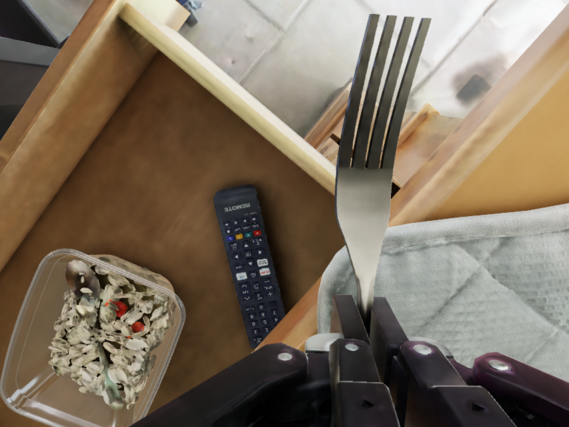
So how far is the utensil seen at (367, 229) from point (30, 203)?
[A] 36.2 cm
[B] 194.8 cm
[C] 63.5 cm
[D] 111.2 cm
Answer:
A
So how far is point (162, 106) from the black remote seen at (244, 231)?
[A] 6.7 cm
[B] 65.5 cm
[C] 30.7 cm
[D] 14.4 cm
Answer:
D
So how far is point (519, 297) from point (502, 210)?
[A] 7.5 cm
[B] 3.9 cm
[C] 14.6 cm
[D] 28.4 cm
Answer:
B
